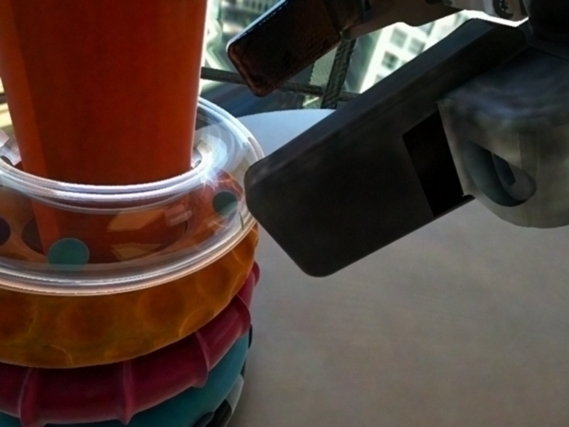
[request] Work out how far the spot at pixel <30, 138> is from the camera's viewpoint.
[reply] Roughly 67 mm.
[request] From the spot at pixel <294, 305>, how far is the spot at pixel <323, 352>?
[reply] Roughly 33 mm.
[request] Who's farther from the camera here, the spot at pixel <221, 305> or the spot at pixel <15, 101>?
[reply] The spot at pixel <221, 305>.
[request] how far is it the spot at pixel <15, 101> to the spot at pixel <221, 305>
[reply] Roughly 61 mm.
[request] Need depth of the spot at pixel <323, 352> from the camera.
[reply] Roughly 189 mm.
[request] Quick one: the spot at pixel <413, 236> or the spot at pixel <294, 305>, which is farther out from the camera?
[reply] The spot at pixel <413, 236>.
[request] Is the separation between the spot at pixel <60, 408> and the camera under 200 mm?
[reply] Yes.
